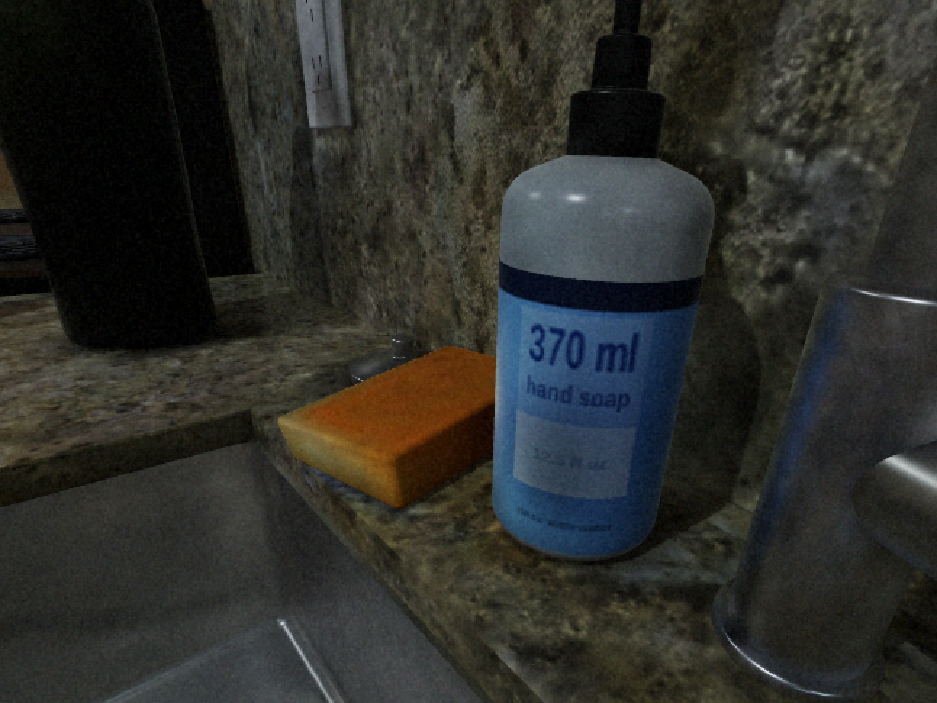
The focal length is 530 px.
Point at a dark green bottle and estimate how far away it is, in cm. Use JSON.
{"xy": [122, 226], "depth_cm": 33.0}
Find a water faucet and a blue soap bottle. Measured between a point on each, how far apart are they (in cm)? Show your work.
Water faucet: at (821, 597), depth ≈ 13.0 cm
Blue soap bottle: at (628, 209), depth ≈ 13.2 cm
Gap in the image plane ≈ 10.8 cm
Depth gap = 13.2 - 13.0 = 0.2 cm
Straight-line distance = √(gap in the image plane² + depth gap²) = √(10.8² + 0.2²) = 10.8 cm
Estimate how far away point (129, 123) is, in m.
0.316
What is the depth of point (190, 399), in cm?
29.7
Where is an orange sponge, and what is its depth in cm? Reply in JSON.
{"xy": [347, 437], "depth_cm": 21.6}
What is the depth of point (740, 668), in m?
0.149
